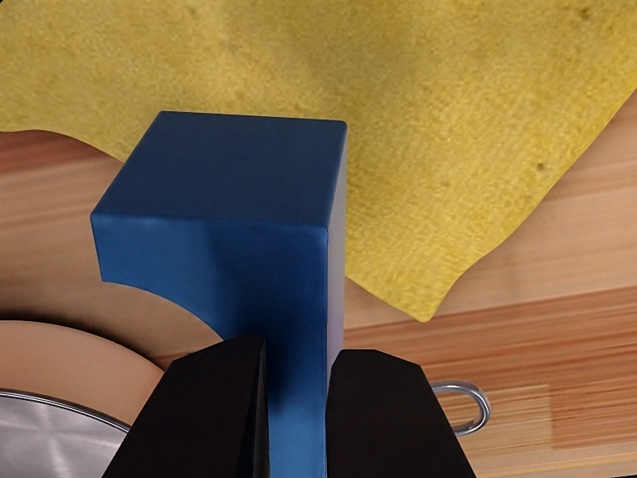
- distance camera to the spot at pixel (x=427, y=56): 14.0 cm
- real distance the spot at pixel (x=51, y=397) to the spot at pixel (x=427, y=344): 9.1 cm
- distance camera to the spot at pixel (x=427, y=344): 19.8 cm
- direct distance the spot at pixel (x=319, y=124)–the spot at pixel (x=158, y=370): 10.3 cm
